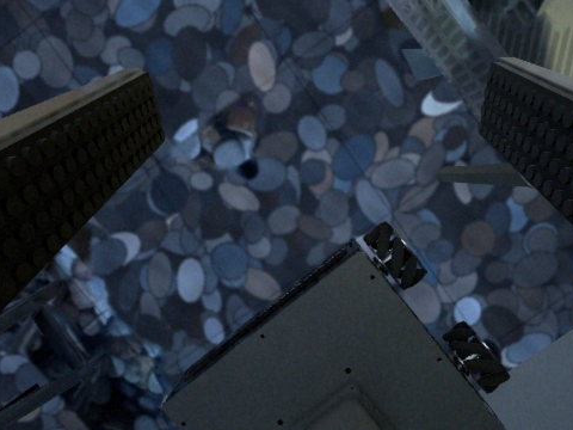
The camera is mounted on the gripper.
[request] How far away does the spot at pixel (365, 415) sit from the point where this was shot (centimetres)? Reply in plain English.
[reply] About 80.6cm from the camera.
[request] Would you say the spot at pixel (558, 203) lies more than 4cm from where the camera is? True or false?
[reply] true
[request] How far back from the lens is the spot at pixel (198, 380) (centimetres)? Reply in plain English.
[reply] 86.2cm.
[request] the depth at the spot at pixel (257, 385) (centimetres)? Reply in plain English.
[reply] It's about 85.1cm away.
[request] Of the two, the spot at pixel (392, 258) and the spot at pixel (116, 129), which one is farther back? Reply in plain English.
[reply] I'd go with the spot at pixel (392, 258).
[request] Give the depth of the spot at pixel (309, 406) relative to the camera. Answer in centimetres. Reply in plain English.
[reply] 84.6cm.
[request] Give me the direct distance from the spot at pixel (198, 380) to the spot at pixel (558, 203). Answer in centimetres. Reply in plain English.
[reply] Looks like 90.0cm.
